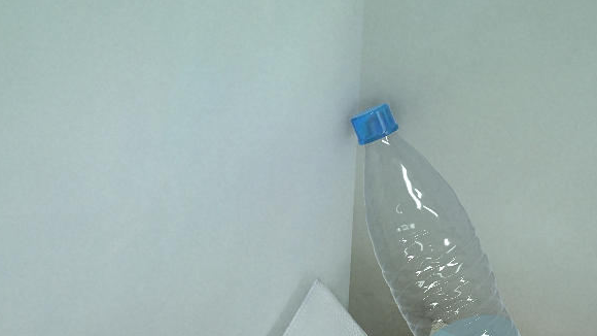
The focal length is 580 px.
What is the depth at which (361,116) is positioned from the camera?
43.0 cm

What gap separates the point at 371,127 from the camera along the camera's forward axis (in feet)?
1.409

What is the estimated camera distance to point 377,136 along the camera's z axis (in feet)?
1.408

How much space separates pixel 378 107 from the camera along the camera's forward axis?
17.02 inches

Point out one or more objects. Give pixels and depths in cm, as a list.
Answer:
- clear plastic water bottle [462,326]: 42.8 cm

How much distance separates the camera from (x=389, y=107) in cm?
44.0

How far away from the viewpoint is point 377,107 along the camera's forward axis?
436 millimetres

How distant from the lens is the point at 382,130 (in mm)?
429
